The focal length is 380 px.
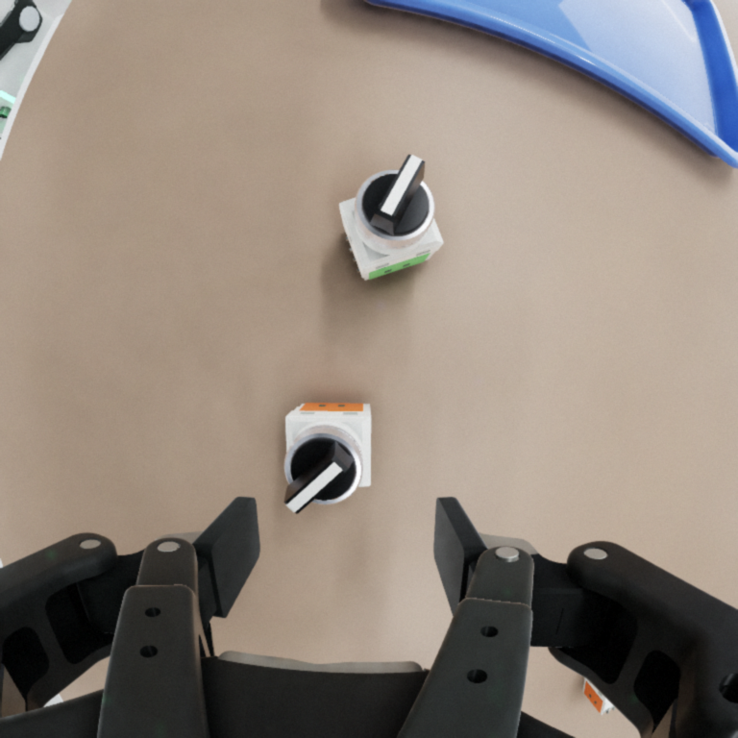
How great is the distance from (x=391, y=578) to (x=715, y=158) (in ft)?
1.253

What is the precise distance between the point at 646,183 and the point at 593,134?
47mm

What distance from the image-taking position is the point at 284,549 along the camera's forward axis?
195mm

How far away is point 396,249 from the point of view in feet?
0.452

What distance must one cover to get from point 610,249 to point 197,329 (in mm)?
235

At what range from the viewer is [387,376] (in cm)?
18.8

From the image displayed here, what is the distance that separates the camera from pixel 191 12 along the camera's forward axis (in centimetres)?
16.6

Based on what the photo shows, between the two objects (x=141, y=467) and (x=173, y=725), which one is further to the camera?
(x=141, y=467)

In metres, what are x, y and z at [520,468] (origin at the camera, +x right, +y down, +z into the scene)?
(0.083, 0.054, 0.193)

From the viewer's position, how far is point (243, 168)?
0.178 m

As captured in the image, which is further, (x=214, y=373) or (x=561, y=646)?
(x=214, y=373)

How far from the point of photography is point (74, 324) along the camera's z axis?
18.4cm

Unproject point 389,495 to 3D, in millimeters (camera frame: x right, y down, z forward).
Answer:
(11, 66, 193)

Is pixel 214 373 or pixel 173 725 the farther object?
pixel 214 373

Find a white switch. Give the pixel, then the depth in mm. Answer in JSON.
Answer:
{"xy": [393, 198], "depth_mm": 111}

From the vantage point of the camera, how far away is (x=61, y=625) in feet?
0.167

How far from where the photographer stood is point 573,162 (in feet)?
0.588

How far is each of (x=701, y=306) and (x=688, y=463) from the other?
4.28 inches
